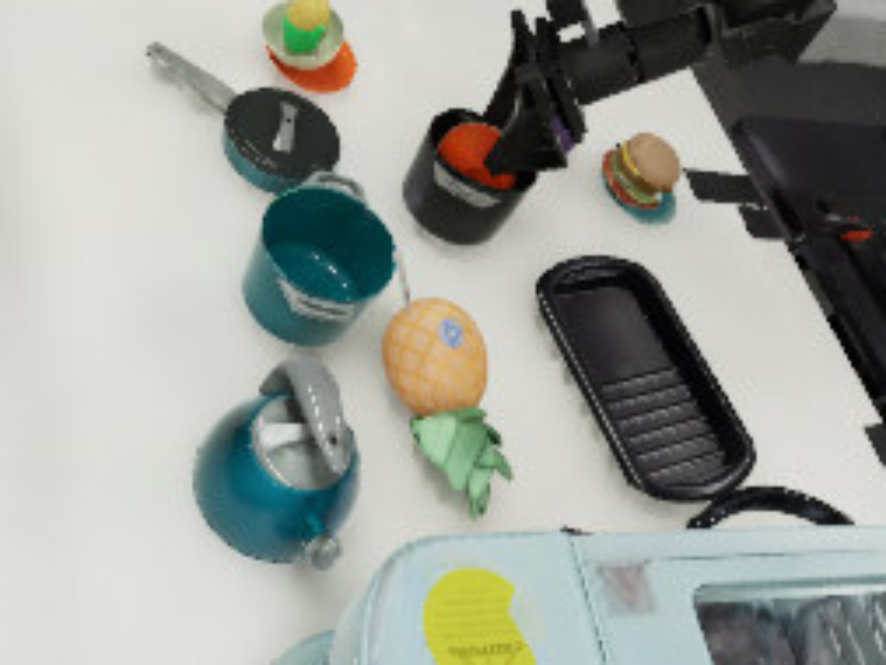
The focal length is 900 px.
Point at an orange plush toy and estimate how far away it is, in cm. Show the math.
Location: (432, 383)
Edges: (403, 399), (486, 362)
Span in pixels = sqrt((486 - 403)^2 + (399 - 362)^2) = 91 px
True span ≈ 7.2 cm
Depth = focal length * true span / span in pixels = 900 * 7.2 / 91 = 71.2 cm
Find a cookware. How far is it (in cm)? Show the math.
Location: (299, 124)
Edges: (228, 107), (335, 160)
Span in pixels = sqrt((335 - 228)^2 + (160 - 107)^2) = 119 px
True span ≈ 11.0 cm
Depth = focal length * true span / span in pixels = 900 * 11.0 / 119 = 83.2 cm
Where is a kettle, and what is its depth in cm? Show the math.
Location: (271, 509)
Edges: (252, 557), (314, 357)
Span in pixels = sqrt((314 - 252)^2 + (557 - 357)^2) = 209 px
True span ≈ 15.1 cm
Depth = focal length * true span / span in pixels = 900 * 15.1 / 209 = 65.0 cm
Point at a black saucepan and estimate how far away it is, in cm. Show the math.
Location: (450, 201)
Edges: (420, 140), (504, 223)
Span in pixels = sqrt((504 - 420)^2 + (223 - 140)^2) = 118 px
True span ≈ 10.9 cm
Depth = focal length * true span / span in pixels = 900 * 10.9 / 118 = 83.1 cm
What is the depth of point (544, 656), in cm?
45.2
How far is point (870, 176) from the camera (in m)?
1.207
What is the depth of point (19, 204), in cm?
73.6
